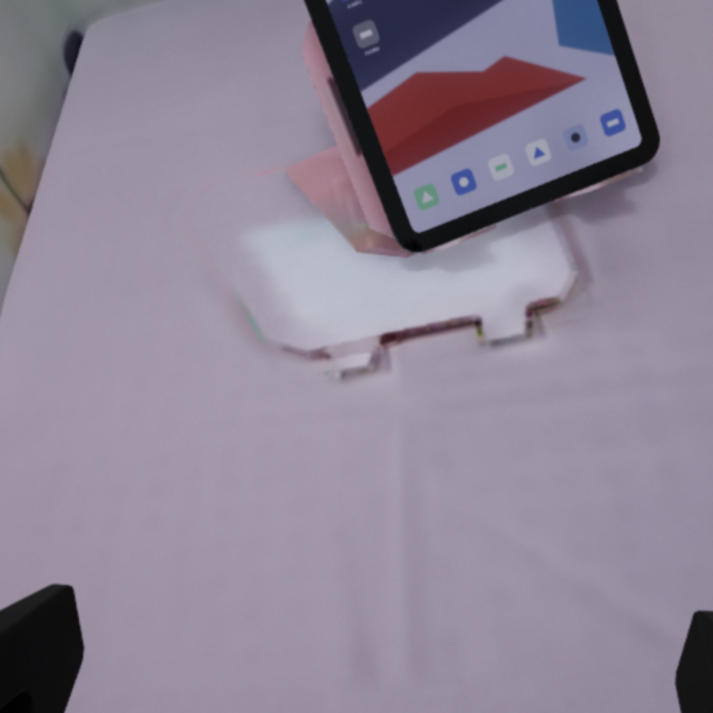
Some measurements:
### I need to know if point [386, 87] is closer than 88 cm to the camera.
Yes.

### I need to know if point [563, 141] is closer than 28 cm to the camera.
No.

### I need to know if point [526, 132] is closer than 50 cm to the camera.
Yes.

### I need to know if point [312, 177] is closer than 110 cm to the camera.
Yes.

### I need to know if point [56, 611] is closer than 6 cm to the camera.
No.

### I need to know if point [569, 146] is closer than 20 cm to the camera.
No.

